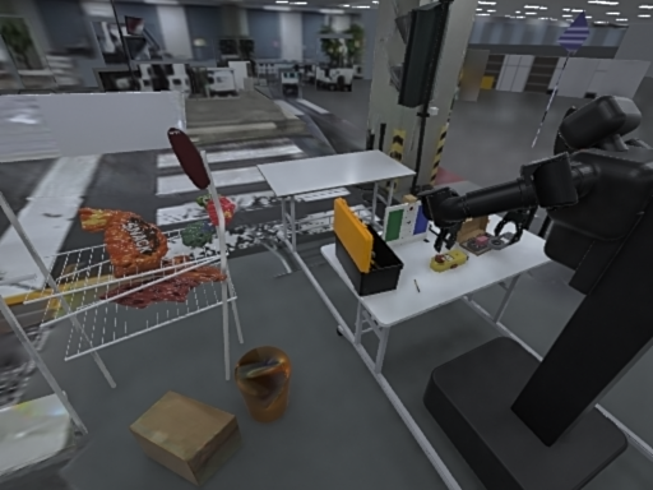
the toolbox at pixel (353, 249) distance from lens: 1.3 m.
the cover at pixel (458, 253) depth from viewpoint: 1.5 m.
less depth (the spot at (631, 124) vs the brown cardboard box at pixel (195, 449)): The spot at (631, 124).
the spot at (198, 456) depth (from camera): 1.3 m.
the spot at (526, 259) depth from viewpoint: 1.6 m.
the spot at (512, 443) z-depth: 1.2 m.
